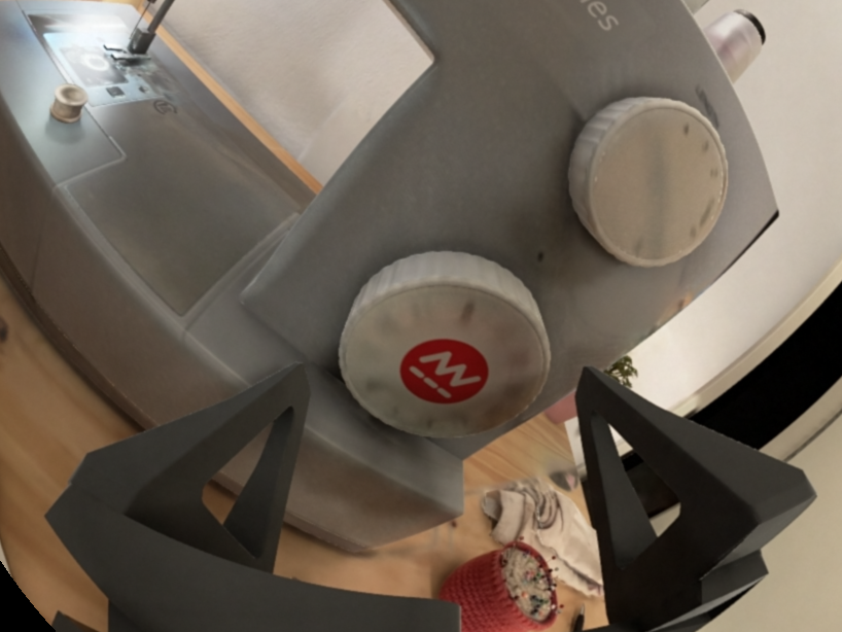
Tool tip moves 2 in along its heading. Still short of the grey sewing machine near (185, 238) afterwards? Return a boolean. false
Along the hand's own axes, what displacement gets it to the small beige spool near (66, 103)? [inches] 6.1 in to the left, 4.2 in up and 0.6 in forward
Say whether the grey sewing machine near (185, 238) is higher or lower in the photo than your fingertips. higher
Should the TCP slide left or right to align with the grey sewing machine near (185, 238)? left
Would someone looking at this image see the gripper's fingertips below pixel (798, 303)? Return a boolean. true
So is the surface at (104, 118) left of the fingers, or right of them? left
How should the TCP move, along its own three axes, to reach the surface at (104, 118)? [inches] 6.2 in to the left, 3.8 in up and 1.6 in forward
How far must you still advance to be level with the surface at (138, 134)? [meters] 0.054 m
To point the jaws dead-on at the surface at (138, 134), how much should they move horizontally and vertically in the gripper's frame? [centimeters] 14.7 cm to the left and 8.5 cm up
